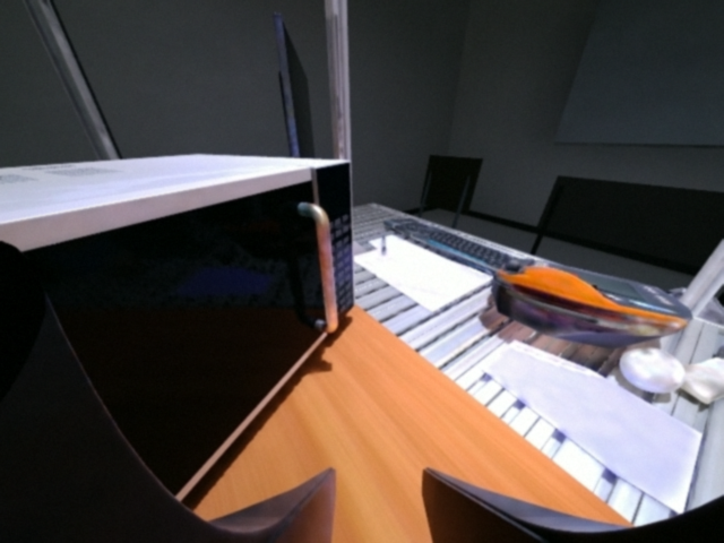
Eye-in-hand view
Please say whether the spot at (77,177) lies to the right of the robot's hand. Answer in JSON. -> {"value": false}
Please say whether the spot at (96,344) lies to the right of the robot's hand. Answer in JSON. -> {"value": false}
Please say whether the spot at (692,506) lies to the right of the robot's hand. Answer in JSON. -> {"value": true}
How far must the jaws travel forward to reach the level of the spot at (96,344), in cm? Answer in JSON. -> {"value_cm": 4.8}
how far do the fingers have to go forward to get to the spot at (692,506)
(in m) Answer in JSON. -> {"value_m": 0.106}
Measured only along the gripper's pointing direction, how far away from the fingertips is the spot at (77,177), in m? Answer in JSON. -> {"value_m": 0.142}
